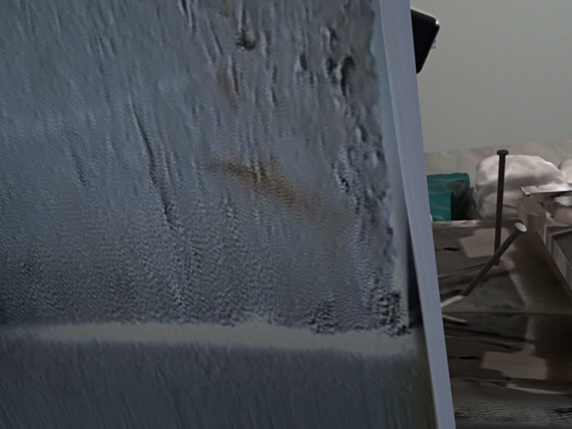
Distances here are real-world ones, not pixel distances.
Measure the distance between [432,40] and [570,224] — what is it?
114 mm

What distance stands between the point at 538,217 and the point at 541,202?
0.060 feet

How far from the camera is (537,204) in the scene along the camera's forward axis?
0.254 m

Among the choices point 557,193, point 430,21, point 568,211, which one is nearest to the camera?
point 430,21

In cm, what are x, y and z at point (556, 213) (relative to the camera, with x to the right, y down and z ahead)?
(12.9, 0.0, 24.4)

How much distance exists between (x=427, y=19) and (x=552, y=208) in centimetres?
11.8

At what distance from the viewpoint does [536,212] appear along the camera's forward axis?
24.7 centimetres

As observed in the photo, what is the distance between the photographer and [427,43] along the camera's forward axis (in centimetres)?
19.7

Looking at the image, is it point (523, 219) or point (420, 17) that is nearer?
point (420, 17)

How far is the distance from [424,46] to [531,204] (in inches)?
4.29

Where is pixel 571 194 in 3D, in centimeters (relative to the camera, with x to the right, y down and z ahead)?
(14.7, -1.0, 26.2)

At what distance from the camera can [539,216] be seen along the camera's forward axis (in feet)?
0.800

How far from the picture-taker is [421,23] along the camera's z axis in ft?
0.638

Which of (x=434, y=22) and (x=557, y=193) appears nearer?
(x=434, y=22)

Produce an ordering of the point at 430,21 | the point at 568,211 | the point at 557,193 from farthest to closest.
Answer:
the point at 557,193 > the point at 568,211 > the point at 430,21

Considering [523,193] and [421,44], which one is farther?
[523,193]

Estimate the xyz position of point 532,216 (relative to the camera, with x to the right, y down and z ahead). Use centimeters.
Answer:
(11.8, 0.1, 24.4)

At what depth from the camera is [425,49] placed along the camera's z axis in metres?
0.198

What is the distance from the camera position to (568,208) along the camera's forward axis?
24.1 centimetres

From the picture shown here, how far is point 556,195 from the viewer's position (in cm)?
26.3

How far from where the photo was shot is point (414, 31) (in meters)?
0.196
